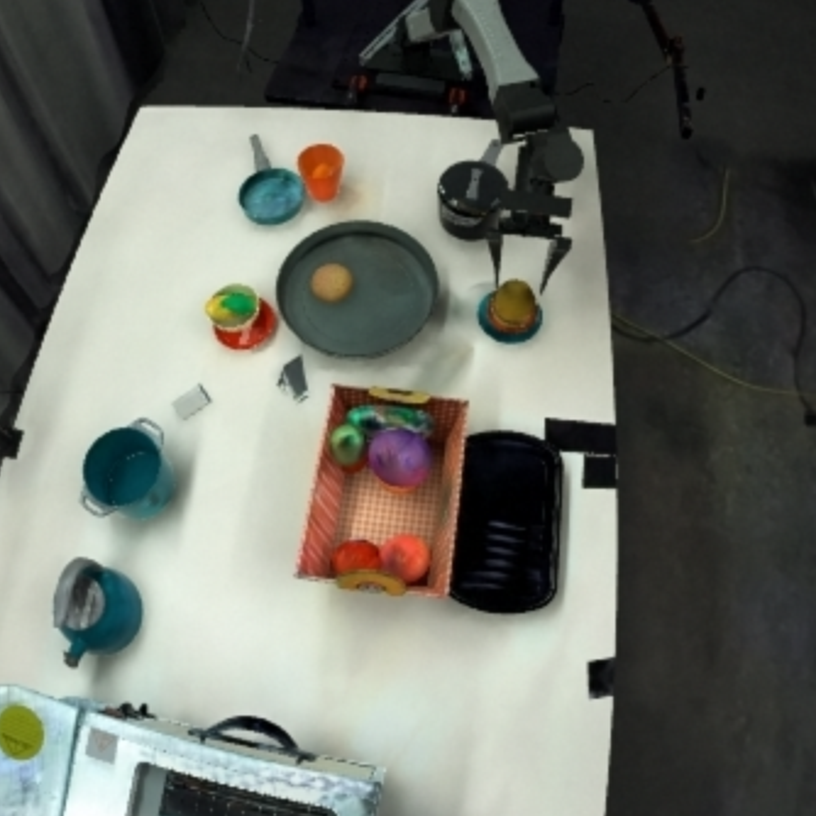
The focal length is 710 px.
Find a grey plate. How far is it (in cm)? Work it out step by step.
Position in the image: (375, 326)
Endpoints: (276, 290), (439, 290)
Size in pixels = 439 - 276 = 163 px
Physical size ≈ 25.0 cm
Depth = focal length · physical size / size in pixels = 710 · 25.0 / 163 = 108.9 cm
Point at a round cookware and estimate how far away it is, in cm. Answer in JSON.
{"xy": [472, 177], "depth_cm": 110.7}
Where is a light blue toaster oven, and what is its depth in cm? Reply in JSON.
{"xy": [69, 773], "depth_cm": 58.5}
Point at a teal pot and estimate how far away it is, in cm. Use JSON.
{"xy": [135, 492], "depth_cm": 95.6}
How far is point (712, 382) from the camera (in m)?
1.843
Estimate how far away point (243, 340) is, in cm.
107.6
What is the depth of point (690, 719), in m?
1.384
